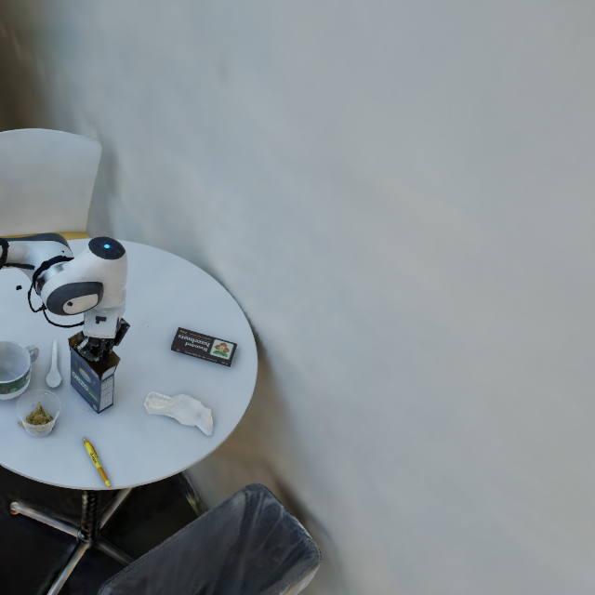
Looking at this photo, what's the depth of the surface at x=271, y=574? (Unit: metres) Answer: 2.48 meters
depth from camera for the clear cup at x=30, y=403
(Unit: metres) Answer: 2.00 meters
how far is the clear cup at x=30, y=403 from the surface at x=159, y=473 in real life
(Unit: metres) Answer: 0.33 meters
